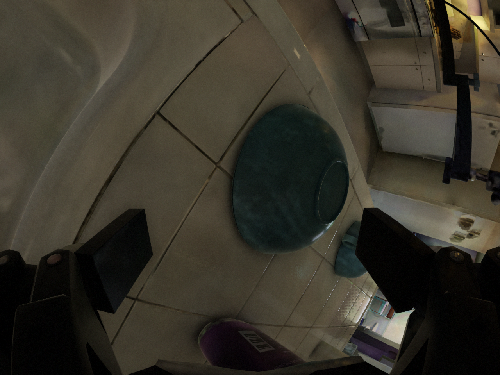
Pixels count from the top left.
The gap from the gripper tips to the blue bowl at (302, 192) is around 7cm.
The left/right displacement of the point at (162, 330) relative to the tool tip is 7cm left.
The lateral correction needed for the point at (159, 70) is to the left.
